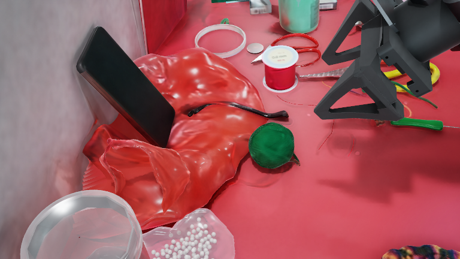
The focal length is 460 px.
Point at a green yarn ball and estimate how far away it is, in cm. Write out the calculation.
Location: (275, 144)
Edges: (266, 123), (277, 167)
Size in pixels = √((277 − 266)² + (167 − 123)²) = 45 px
Physical size ≈ 5.5 cm
Distance = focal length × physical size ÷ size in pixels = 460 × 5.5 ÷ 45 = 56.2 cm
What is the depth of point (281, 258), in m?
0.487
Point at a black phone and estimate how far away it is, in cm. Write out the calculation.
Location: (157, 119)
Edges: (85, 44), (168, 139)
Size in pixels = √((168 − 85)² + (139 − 44)²) = 126 px
Physical size ≈ 16.2 cm
Distance = focal length × physical size ÷ size in pixels = 460 × 16.2 ÷ 126 = 59.1 cm
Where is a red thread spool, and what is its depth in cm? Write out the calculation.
Location: (284, 77)
Edges: (280, 45), (280, 92)
Size in pixels = 92 − 45 = 47 px
Physical size ≈ 6.8 cm
Distance = focal length × physical size ÷ size in pixels = 460 × 6.8 ÷ 47 = 66.6 cm
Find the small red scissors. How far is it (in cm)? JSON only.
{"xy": [314, 48], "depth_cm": 72.3}
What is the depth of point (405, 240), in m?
0.491
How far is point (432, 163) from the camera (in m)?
0.559
